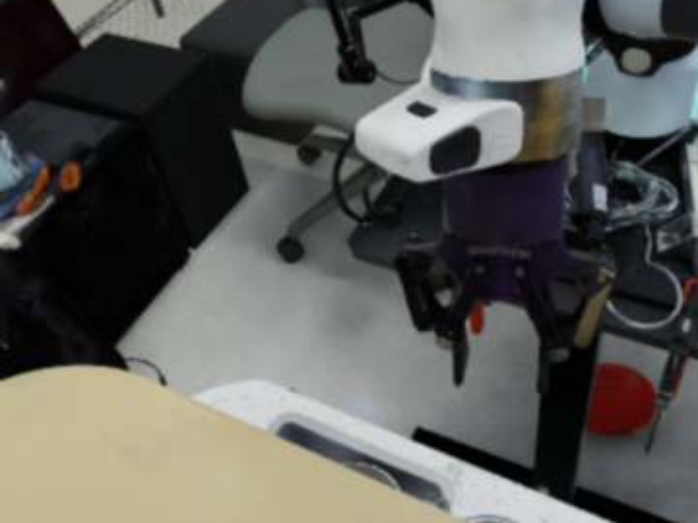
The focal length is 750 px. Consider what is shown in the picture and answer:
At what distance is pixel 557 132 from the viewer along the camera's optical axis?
15.84 inches

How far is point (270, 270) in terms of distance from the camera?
194.2 centimetres

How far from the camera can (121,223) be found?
70.93 inches

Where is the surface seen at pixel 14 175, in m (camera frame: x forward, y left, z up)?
(1.445, 0.637, 0.165)

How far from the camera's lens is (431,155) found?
0.383 meters

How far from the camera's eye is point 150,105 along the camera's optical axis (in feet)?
5.638

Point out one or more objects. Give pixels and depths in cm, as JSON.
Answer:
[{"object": "grey cable", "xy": [623, 171], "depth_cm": 95.7}]

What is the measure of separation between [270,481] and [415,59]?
130.9 cm

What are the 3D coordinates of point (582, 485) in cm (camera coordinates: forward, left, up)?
(144.8, -45.1, -43.1)

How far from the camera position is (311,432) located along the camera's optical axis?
0.966 metres

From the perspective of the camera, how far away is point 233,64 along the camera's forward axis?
2.128 metres

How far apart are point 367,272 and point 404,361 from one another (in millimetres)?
289

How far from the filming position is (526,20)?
0.372 m

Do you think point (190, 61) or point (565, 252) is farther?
point (190, 61)

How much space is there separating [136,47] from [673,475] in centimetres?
157.4

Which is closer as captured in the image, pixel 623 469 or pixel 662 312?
pixel 662 312

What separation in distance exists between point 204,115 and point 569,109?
5.217 feet

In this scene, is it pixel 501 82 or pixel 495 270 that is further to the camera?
pixel 495 270
